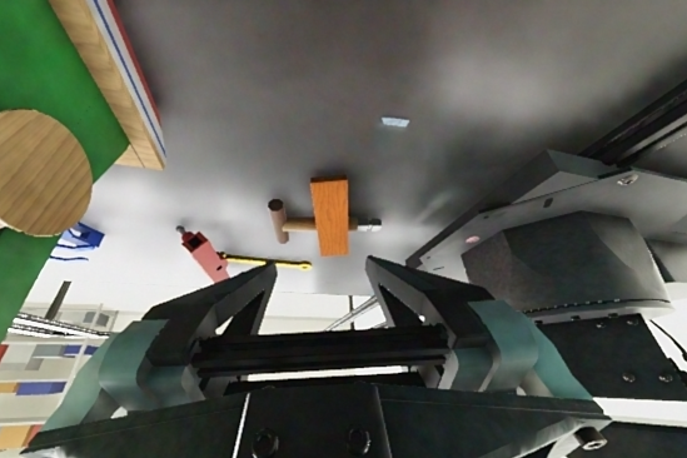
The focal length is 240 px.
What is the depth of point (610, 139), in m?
0.167
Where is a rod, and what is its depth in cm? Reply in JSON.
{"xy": [255, 260], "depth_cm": 33.8}
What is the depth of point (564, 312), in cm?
17.2
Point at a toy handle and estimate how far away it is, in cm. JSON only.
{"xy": [300, 223], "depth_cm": 24.5}
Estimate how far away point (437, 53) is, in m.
0.124
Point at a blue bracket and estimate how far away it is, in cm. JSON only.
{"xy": [91, 233], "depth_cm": 26.6}
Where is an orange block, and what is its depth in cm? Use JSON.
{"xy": [333, 228], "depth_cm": 22.7}
